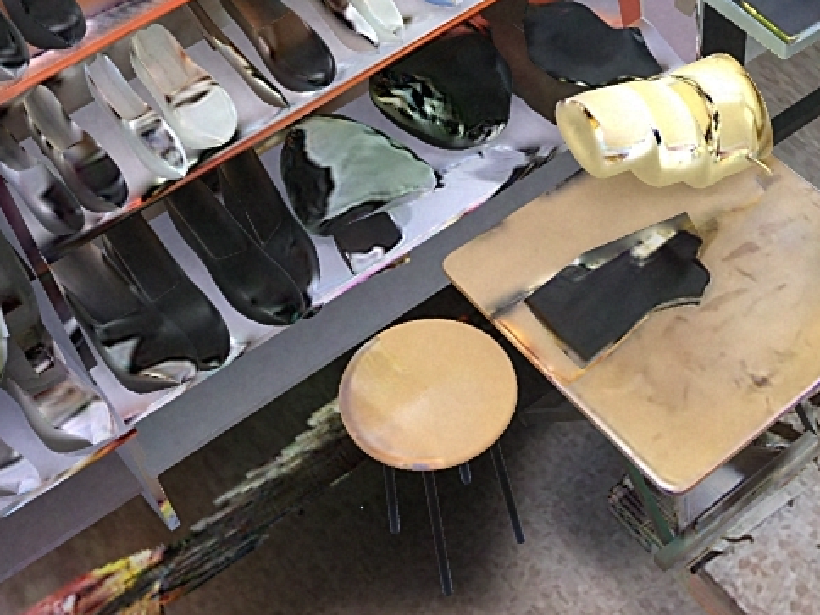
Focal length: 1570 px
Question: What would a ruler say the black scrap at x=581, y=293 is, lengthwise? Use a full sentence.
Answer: Lengthwise, the black scrap at x=581, y=293 comes in at around 0.32 m.

